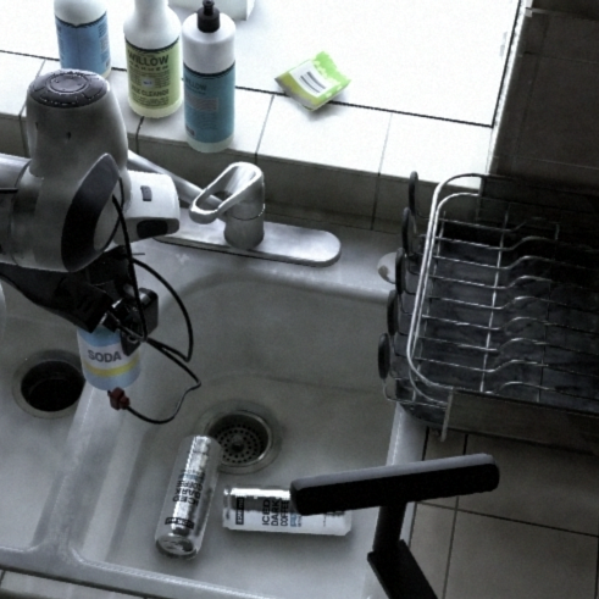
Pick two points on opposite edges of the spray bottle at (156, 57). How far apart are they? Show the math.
True span ~ 6.7 cm
Edges: (125, 59), (180, 57)
Apparent span = sqrt((180 - 125)**2 + (59 - 57)**2) = 55 px
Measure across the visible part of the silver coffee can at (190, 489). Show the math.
True span ~ 16.1 cm
Edges: (173, 558), (204, 434)
Apparent span = sqrt((204 - 173)**2 + (558 - 434)**2) = 128 px
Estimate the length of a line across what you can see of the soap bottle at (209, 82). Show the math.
True span ~ 6.2 cm
Edges: (182, 82), (235, 82)
Apparent span = 235 - 182 = 53 px
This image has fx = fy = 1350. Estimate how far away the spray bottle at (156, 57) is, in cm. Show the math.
Distance = focal length * true span / apparent span = 1350 * 6.7 / 55 = 164.5 cm
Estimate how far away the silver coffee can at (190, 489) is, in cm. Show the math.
Distance = focal length * true span / apparent span = 1350 * 16.1 / 128 = 169.8 cm
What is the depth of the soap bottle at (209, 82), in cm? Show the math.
Distance = focal length * true span / apparent span = 1350 * 6.2 / 53 = 157.9 cm
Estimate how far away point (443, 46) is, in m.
1.791
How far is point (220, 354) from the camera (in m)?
1.790
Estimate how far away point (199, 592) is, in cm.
141.3
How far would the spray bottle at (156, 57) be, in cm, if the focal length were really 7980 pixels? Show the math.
Distance = focal length * true span / apparent span = 7980 * 6.7 / 55 = 972.1 cm
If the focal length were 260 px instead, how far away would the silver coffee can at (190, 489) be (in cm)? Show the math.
Distance = focal length * true span / apparent span = 260 * 16.1 / 128 = 32.7 cm
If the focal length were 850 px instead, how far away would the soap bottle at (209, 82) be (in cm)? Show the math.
Distance = focal length * true span / apparent span = 850 * 6.2 / 53 = 99.4 cm
